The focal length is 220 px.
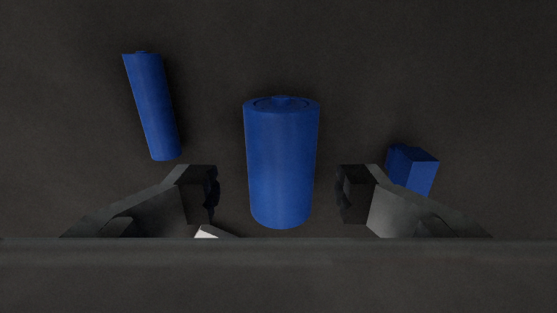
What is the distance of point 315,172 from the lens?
0.132m

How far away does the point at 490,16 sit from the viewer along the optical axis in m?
0.097

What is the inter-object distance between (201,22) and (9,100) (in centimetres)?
11.2

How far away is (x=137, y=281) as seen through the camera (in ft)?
0.105

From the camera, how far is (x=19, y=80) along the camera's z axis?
11.0cm

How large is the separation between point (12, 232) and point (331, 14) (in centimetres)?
25.1

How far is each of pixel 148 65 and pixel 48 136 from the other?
0.086 m

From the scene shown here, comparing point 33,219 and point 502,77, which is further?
point 33,219

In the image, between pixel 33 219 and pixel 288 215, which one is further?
pixel 33 219

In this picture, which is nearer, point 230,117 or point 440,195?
point 230,117

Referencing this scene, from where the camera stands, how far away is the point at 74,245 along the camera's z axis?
0.127 feet

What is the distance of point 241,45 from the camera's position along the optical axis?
0.335 feet

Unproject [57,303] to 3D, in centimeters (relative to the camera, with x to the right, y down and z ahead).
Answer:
(-3.0, 2.0, 2.9)

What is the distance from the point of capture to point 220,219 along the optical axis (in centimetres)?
14.9

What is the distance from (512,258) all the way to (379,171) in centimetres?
4.5

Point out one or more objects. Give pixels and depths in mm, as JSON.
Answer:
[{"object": "thin blue cylinder", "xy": [147, 76], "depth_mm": 93}, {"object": "large blue cylinder", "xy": [282, 182], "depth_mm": 93}]

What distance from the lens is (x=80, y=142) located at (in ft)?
0.408

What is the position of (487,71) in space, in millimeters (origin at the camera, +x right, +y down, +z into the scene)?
(103, -42, 107)
